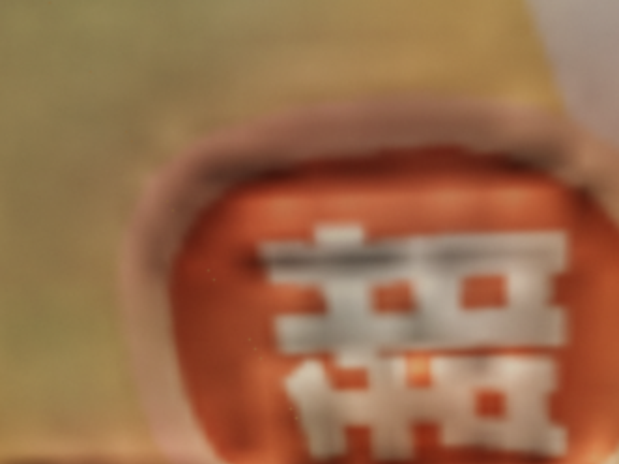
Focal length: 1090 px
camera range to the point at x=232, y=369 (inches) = 2.4
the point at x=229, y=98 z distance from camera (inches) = 2.1
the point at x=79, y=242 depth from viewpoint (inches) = 2.3
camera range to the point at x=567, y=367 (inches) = 2.4
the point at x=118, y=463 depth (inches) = 2.5
